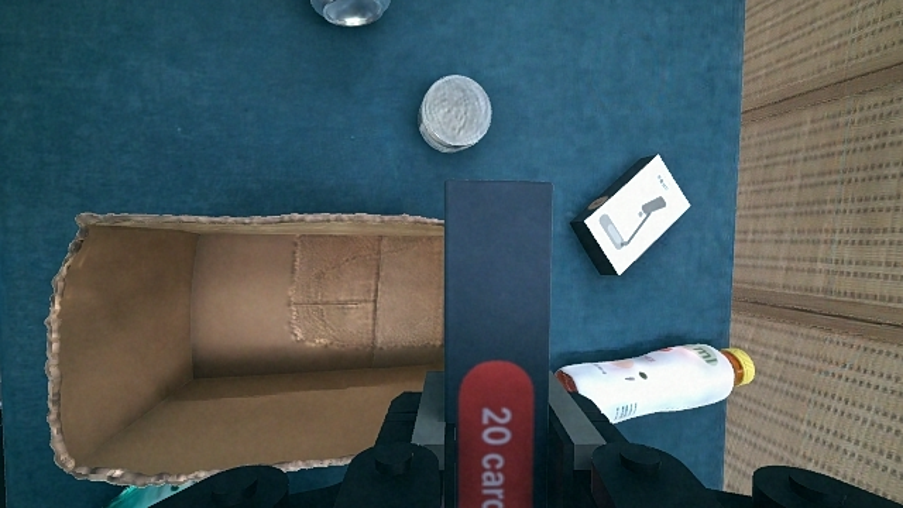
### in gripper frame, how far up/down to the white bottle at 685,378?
Down by 0.099 metres

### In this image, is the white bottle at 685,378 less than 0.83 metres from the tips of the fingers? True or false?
True

